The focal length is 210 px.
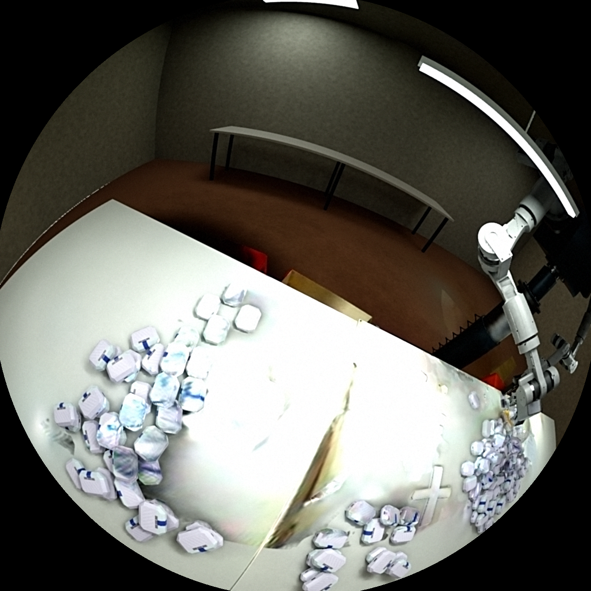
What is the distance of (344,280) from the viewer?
1.782 metres

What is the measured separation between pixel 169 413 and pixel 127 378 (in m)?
0.101

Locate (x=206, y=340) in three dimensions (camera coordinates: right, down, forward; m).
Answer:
(-0.171, 0.086, 0.368)

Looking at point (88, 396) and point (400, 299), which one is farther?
point (400, 299)

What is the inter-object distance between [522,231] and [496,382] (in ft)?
4.630

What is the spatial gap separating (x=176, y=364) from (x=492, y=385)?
1.774m

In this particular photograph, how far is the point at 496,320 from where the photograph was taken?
21.29 inches

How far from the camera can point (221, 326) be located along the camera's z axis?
38.3 centimetres

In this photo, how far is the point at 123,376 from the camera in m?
0.245

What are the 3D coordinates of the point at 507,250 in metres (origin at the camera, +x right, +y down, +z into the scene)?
(0.353, -0.076, 0.211)

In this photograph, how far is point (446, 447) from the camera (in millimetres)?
329

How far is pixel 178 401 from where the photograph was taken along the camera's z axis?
0.271m

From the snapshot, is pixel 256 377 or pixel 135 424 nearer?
pixel 135 424

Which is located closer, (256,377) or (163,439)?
(163,439)

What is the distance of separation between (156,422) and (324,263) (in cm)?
175.7

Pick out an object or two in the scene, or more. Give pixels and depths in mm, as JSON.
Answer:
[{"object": "rounded packet", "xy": [125, 456], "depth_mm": 166}, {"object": "white rounded packets", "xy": [195, 369], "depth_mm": 311}]

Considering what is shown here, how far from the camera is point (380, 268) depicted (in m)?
2.097

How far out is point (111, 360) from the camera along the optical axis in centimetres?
24.8
